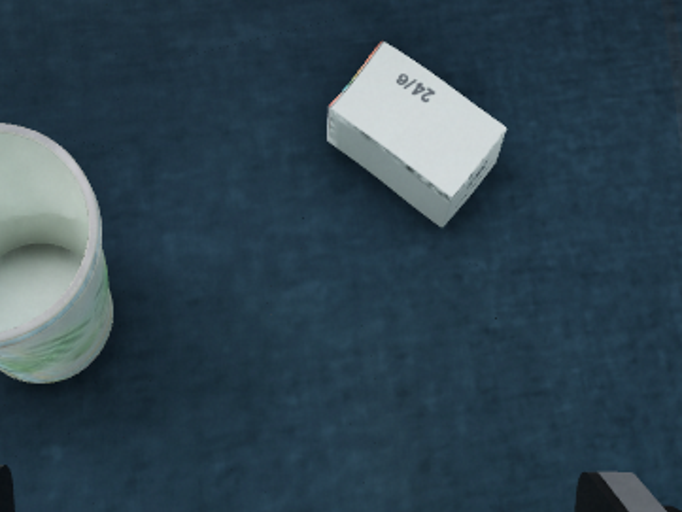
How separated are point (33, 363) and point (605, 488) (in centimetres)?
22.6

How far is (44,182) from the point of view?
32.0 centimetres

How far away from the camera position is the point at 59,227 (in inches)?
13.74

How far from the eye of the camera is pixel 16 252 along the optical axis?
361 millimetres

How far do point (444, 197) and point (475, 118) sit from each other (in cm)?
3.3

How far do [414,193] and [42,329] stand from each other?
15.9 centimetres

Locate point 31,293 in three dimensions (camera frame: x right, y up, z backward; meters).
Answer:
(-0.116, -0.014, -0.356)

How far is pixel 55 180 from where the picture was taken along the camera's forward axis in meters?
0.314

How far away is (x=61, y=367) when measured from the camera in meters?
0.338

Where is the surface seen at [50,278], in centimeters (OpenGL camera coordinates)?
(-10.9, -0.8, -35.8)

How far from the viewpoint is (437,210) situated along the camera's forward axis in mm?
377

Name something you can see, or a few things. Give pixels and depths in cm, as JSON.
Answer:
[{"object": "small white box", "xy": [380, 108], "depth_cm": 37.2}, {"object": "white paper cup", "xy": [6, 218], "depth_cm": 34.3}]

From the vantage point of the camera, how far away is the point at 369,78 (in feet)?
1.236

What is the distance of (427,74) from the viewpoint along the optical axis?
379 mm
